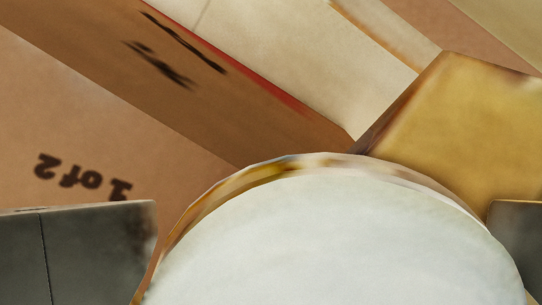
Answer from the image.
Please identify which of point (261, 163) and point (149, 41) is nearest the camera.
point (261, 163)
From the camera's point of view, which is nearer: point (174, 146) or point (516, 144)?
point (516, 144)
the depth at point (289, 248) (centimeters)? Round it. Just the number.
9
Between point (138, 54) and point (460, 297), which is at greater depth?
point (138, 54)
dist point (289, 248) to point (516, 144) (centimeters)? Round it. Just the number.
7
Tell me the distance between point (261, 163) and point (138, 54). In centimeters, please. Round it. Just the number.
23
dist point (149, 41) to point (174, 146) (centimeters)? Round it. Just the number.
22
